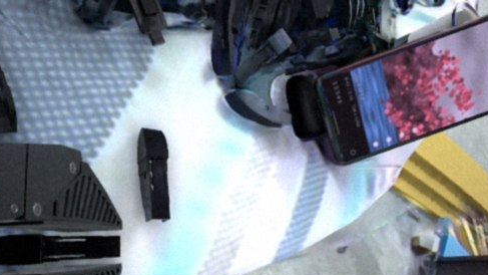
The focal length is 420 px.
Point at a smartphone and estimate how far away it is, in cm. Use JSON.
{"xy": [394, 84], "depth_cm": 32.0}
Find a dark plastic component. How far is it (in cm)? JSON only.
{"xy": [151, 12], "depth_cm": 22.9}
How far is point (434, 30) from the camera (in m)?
0.34
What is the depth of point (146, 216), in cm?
22.5
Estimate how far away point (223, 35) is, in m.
0.28
